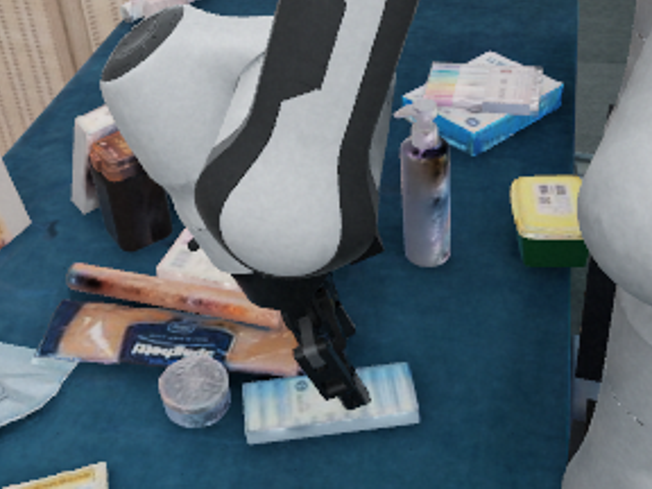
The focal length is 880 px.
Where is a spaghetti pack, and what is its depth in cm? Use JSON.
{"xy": [114, 333], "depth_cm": 83.5}
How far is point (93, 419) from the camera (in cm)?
78.1
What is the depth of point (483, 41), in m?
1.262
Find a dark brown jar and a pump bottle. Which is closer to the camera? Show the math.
Dark brown jar: at (146, 225), depth ~ 95.3 cm
Pump bottle: at (429, 225), depth ~ 85.6 cm
Compare the depths: 85.6 < 95.3
Closer to the camera: pump bottle
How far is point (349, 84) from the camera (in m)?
0.410
